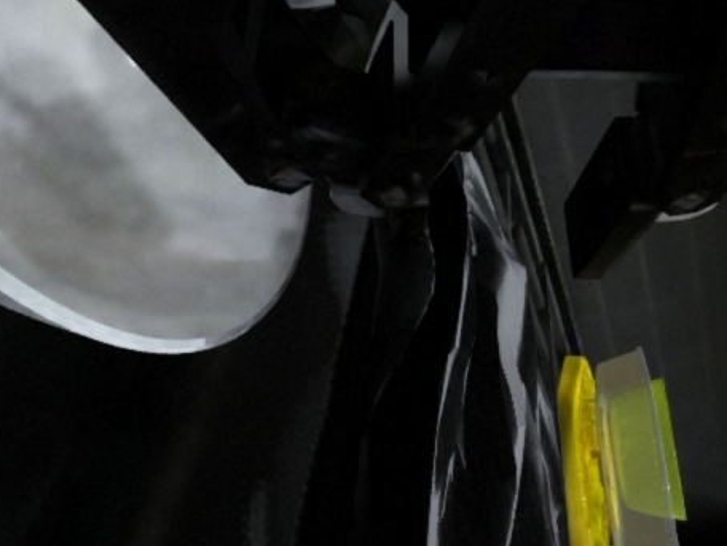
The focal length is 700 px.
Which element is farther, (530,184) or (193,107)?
(530,184)

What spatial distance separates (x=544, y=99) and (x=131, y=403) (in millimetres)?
488

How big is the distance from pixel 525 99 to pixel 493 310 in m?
0.437

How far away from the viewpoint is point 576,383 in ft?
1.852

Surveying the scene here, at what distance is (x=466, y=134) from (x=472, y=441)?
0.380ft

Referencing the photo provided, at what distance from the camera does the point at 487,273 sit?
238 mm

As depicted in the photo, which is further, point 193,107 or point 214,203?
point 214,203

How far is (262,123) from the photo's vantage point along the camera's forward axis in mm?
105

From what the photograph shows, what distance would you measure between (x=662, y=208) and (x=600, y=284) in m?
0.635

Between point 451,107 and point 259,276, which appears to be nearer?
point 451,107

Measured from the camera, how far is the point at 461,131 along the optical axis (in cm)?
9.9

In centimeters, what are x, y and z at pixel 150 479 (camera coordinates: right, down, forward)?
(-6.0, 5.8, 19.7)

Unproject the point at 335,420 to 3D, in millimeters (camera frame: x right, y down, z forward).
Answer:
(-8, 41, 194)

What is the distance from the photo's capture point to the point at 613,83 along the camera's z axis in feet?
1.947

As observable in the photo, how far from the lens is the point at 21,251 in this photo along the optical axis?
0.165 m

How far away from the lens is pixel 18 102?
0.199 metres

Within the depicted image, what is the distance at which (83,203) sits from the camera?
0.196m
